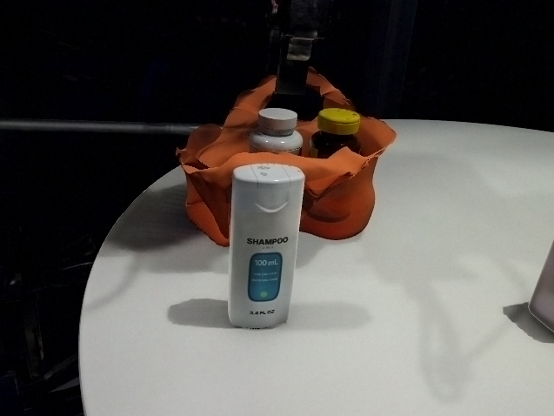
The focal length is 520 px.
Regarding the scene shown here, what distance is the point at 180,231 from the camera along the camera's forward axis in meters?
0.492

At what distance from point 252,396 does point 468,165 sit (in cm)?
50.4

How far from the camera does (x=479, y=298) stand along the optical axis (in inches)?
17.12

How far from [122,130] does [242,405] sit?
1095mm

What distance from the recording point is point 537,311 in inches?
16.10

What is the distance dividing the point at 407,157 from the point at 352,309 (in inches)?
14.51

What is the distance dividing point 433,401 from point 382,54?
1.043 m

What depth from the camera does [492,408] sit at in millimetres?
331

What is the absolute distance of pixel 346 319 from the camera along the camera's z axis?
0.395 metres

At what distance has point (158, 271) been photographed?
43.1 centimetres

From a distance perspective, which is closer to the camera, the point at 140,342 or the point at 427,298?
the point at 140,342

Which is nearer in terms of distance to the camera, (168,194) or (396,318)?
(396,318)

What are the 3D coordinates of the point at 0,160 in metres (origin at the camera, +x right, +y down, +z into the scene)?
(-0.717, -0.122, 1.288)

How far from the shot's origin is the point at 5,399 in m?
0.442

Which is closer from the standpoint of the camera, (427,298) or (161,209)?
(427,298)

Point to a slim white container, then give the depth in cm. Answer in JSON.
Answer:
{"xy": [258, 287], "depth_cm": 35.9}

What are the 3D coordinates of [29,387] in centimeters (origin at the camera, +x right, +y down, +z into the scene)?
(-22.4, 16.3, 45.3)

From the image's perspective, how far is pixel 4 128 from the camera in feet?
4.156
